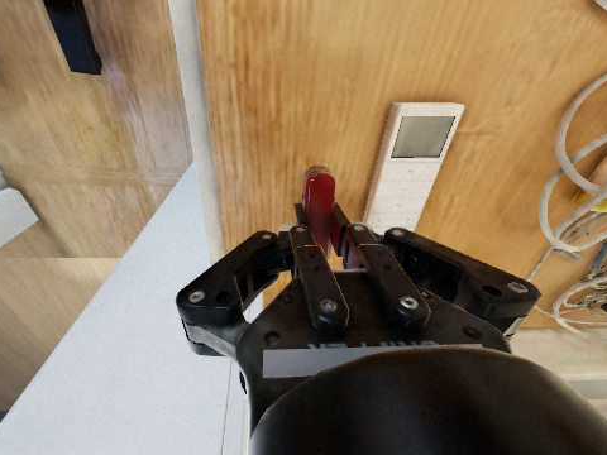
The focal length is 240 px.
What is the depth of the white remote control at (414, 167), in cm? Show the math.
Physical size ≈ 4.4 cm
Opposite edges: (378, 158), (437, 173)
Size in pixels = √((437 - 378)² + (173 - 158)²) = 61 px
Distance = focal length × physical size / size in pixels = 240 × 4.4 / 61 = 17.3 cm
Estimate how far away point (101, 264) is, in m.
1.202
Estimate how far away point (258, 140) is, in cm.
16.8
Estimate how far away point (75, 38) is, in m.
0.615
